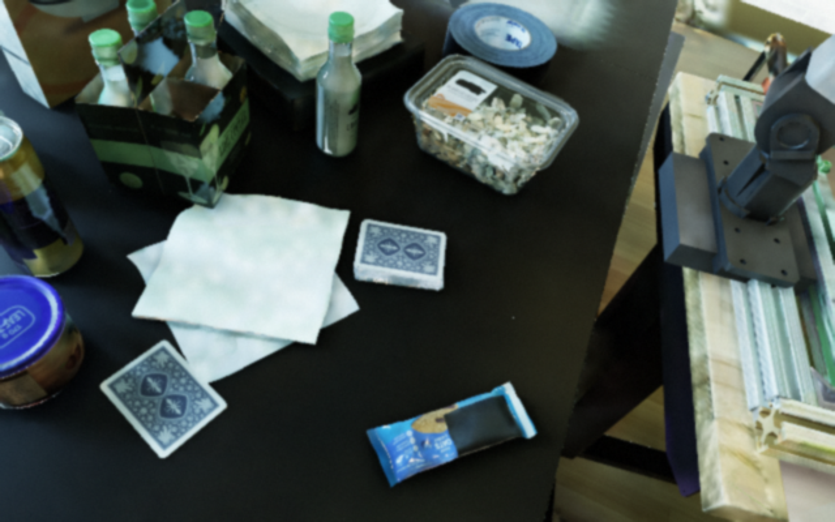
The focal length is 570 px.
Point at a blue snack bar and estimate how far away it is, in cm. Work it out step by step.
Location: (411, 439)
Edges: (379, 458), (524, 407)
Size in the image = sqrt((524 - 379)**2 + (458 - 407)**2) = 154 px
Physical size ~ 13.7 cm
Depth = focal length * physical size / size in the image = 570 * 13.7 / 154 = 50.7 cm
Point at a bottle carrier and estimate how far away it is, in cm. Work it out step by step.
Location: (149, 153)
Edges: (110, 185), (237, 56)
Size in the image = sqrt((237 - 110)**2 + (185 - 56)**2) = 181 px
Physical size ~ 18.8 cm
Depth = focal length * physical size / size in the image = 570 * 18.8 / 181 = 59.2 cm
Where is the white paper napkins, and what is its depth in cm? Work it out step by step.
Location: (274, 260)
Edges: (163, 250), (332, 276)
Size in the image = sqrt((332 - 163)**2 + (276 - 250)**2) = 171 px
Physical size ~ 16.7 cm
Depth = focal length * physical size / size in the image = 570 * 16.7 / 171 = 55.7 cm
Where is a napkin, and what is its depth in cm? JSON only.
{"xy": [219, 351], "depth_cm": 50.7}
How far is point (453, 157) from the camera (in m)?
0.67
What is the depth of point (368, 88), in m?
0.73
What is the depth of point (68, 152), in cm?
61.7
